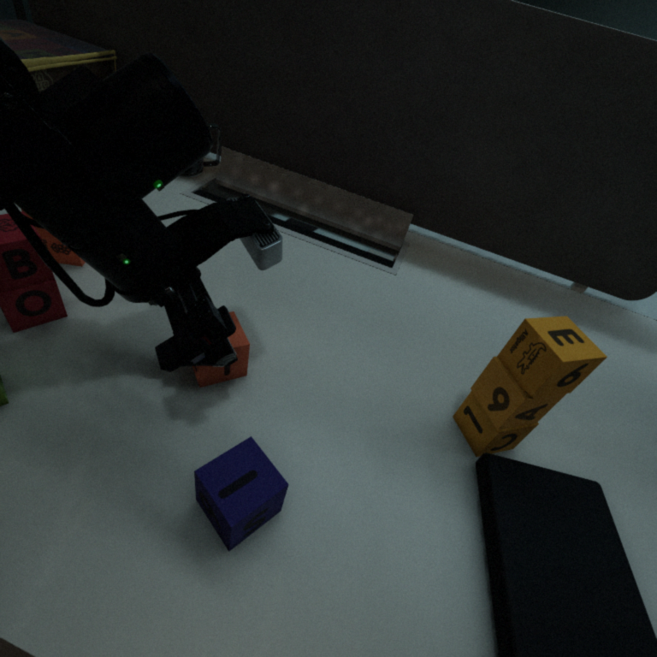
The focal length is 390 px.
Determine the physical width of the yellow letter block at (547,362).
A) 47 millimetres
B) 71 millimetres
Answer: B)
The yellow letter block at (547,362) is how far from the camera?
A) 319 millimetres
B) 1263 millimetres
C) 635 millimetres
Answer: A)
